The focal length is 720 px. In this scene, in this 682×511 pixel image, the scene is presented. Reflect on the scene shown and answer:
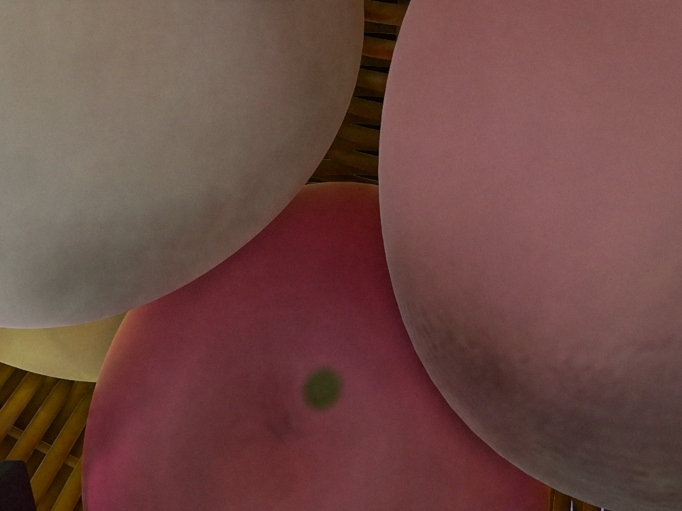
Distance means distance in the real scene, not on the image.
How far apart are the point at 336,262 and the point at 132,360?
0.033 meters

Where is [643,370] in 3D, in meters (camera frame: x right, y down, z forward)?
(0.020, 0.008, 0.048)

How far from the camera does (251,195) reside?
78mm

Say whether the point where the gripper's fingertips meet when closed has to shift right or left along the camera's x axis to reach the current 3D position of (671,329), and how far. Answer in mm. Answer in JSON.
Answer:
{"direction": "right", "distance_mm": 23}

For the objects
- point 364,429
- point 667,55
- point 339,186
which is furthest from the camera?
point 339,186

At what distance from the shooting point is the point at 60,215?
0.221ft

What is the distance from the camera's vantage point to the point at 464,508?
8.3 centimetres

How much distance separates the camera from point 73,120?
6.2cm

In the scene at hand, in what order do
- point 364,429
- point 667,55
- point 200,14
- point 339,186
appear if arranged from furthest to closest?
point 339,186, point 364,429, point 200,14, point 667,55

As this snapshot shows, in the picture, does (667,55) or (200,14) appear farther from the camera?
(200,14)

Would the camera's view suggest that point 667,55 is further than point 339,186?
No

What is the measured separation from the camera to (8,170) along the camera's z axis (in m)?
0.064

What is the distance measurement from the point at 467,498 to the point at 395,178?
0.042 meters

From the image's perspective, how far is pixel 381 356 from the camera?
0.297 feet

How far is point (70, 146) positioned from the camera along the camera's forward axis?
0.207 ft

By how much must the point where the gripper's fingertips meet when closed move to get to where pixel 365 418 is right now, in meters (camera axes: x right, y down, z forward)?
(0.005, -0.016, -0.019)

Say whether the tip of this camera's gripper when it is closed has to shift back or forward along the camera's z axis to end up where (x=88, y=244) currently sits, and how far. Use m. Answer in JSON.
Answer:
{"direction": "back", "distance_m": 0.037}

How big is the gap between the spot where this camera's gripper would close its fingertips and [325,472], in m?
0.021

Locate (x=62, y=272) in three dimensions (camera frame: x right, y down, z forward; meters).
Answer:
(-0.029, 0.002, 0.074)

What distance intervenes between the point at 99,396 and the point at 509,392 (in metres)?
0.072

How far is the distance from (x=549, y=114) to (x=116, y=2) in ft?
0.122

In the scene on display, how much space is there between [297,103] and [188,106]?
0.013m

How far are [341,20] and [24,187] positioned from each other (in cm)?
3.7

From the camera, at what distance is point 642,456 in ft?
0.176

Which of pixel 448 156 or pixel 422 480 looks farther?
pixel 422 480

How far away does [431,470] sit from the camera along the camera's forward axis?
0.084m

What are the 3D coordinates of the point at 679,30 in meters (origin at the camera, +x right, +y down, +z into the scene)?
(0.020, -0.014, 0.043)
